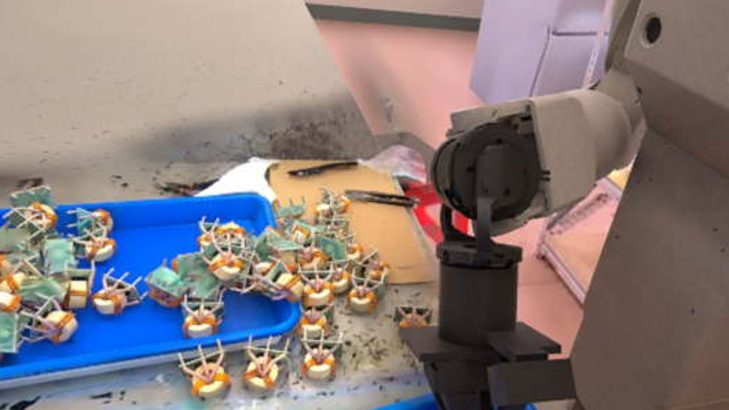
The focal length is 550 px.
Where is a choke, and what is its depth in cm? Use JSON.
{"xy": [58, 325], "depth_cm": 46.5}
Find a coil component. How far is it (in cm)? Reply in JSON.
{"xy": [312, 288], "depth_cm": 53.6}
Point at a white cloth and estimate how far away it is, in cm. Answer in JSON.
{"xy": [231, 180], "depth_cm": 72.4}
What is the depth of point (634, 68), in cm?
56.1
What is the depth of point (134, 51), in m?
1.180
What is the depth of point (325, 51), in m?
1.368
